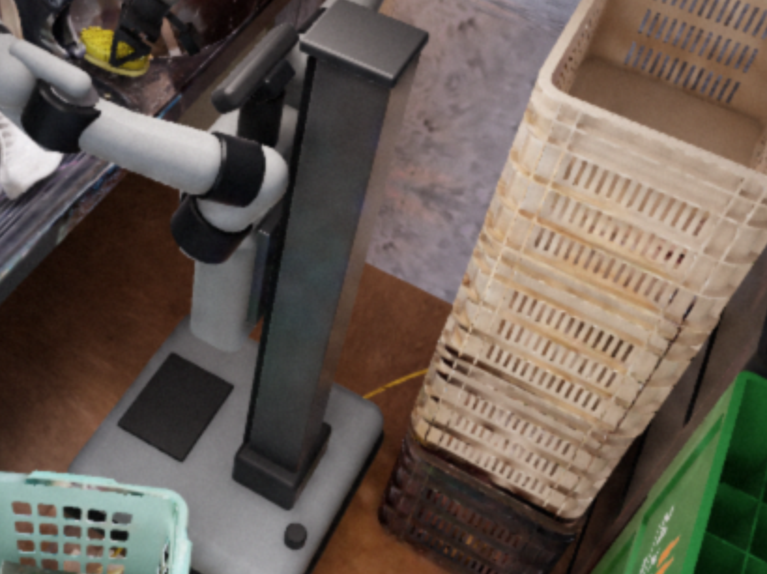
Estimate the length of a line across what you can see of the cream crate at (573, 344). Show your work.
True span ≈ 34.5 cm
Edges: (456, 293), (678, 378)
Apparent span = sqrt((678 - 456)^2 + (378 - 293)^2) = 238 px
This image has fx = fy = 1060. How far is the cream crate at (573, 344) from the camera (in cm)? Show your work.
Depth = focal length * true span / apparent span = 1060 * 34.5 / 238 = 153.7 cm
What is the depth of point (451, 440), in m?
1.944
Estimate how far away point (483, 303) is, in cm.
163.6
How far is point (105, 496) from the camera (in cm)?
171.9
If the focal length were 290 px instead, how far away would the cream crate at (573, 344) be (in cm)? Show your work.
Depth = focal length * true span / apparent span = 290 * 34.5 / 238 = 42.0 cm
